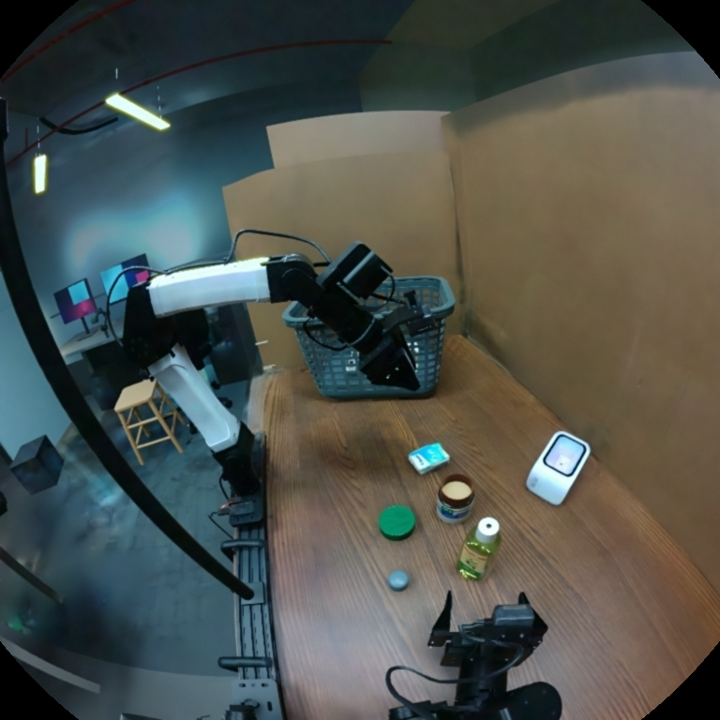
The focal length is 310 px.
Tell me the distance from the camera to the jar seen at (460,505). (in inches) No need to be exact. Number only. 19
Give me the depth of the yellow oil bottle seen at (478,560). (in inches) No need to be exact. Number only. 14
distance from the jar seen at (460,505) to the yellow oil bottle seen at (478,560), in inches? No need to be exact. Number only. 5
